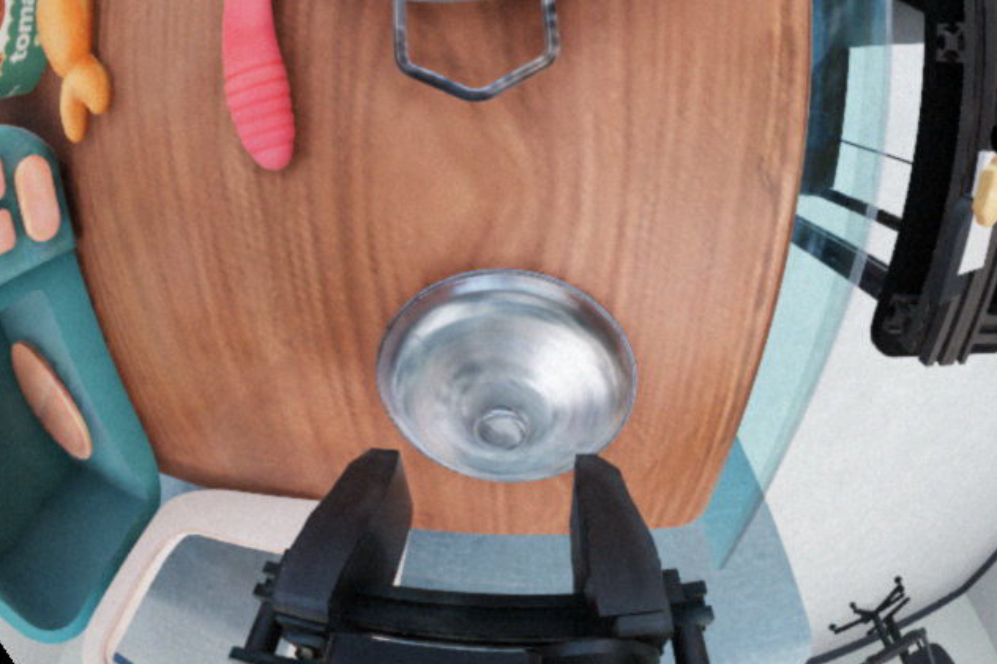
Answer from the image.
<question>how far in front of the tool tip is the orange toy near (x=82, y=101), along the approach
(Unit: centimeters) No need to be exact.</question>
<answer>4 centimeters</answer>
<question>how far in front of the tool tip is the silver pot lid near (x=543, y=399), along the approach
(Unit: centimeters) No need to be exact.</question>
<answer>3 centimeters</answer>
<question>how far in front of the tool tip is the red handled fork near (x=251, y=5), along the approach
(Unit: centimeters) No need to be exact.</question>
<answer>3 centimeters</answer>
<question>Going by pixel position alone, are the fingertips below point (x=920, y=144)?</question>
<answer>yes</answer>
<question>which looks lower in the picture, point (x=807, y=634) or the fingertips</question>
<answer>point (x=807, y=634)</answer>
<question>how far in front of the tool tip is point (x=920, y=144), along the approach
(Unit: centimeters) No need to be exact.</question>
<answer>8 centimeters</answer>
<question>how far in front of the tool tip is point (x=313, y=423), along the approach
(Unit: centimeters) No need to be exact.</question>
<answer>5 centimeters</answer>
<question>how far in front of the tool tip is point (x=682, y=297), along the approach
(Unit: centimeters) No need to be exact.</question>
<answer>5 centimeters</answer>
